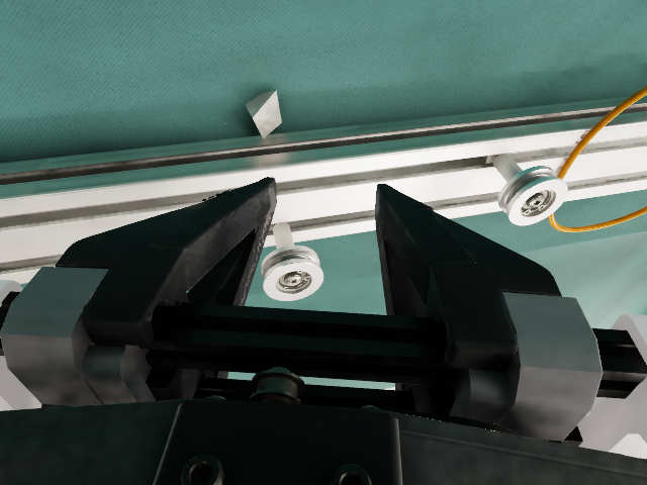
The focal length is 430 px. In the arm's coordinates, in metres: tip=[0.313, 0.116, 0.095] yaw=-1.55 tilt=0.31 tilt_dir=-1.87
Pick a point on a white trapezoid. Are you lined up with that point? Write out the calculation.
White trapezoid: at (265, 118)
Where the gripper would land: (287, 82)
Gap right in the image ≈ -0.013 m
Gap up in the image ≈ -0.014 m
Image right, in the arm's axes = (cos(yaw), sin(yaw)) = (cos(-1.55), sin(-1.55)) = (0.021, -1.000)
Image up, in the arm's axes = (-sin(yaw), cos(yaw)) = (1.000, 0.021)
Move = gap right × image right + gap up × image up = -0.013 × (0.021, -1.000) + (-0.014) × (1.000, 0.021) = (-0.014, 0.013) m
Goal = tip + move = (0.313, 0.116) + (-0.014, 0.013) = (0.299, 0.129) m
Length of the move = √((-0.014)² + 0.013²) = 0.019 m
Lined up (within 0.02 m)? 0.019 < 0.02, so yes
